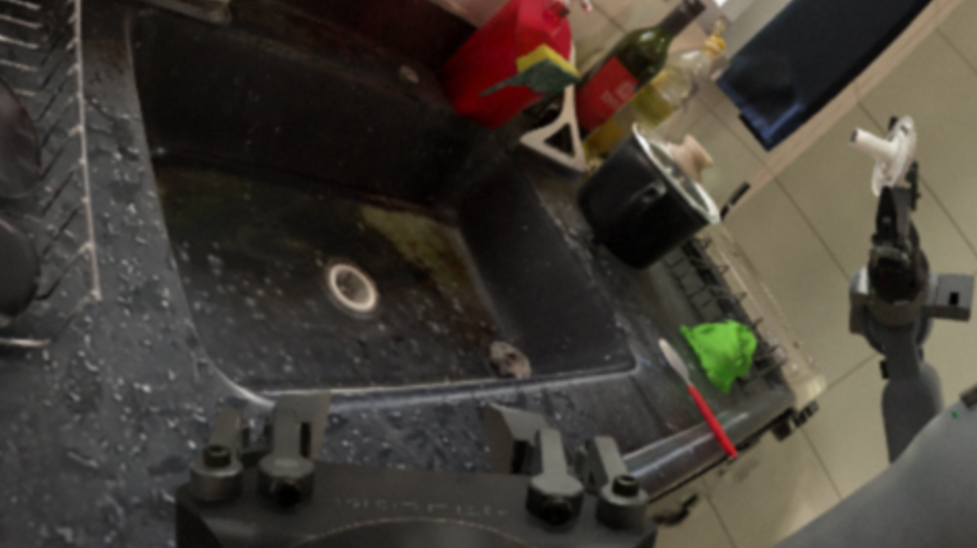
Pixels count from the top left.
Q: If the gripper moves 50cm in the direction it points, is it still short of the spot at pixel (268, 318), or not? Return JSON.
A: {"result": false}
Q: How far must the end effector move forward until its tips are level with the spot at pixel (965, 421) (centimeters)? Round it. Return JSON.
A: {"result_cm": 3}
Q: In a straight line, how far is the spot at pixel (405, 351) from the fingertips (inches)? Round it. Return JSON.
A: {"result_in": 15}
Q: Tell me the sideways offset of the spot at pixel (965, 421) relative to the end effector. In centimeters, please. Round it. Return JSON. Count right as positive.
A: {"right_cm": 32}
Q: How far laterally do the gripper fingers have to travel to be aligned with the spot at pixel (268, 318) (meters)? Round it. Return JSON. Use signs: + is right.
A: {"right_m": -0.11}
